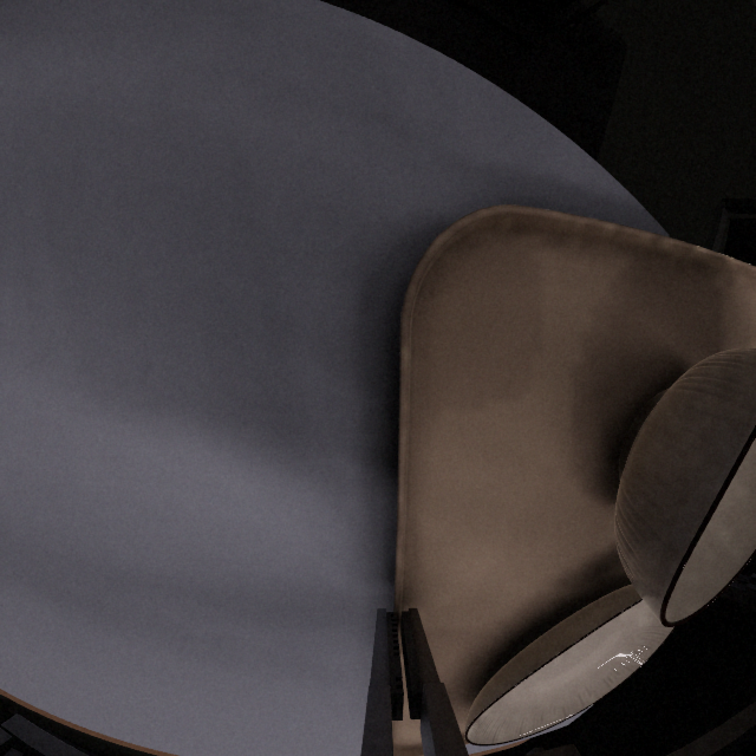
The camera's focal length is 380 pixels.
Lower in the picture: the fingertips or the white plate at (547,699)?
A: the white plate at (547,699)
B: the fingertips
A

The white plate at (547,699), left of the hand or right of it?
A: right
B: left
A

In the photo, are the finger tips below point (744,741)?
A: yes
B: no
B

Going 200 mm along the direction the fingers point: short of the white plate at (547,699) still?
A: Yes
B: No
B

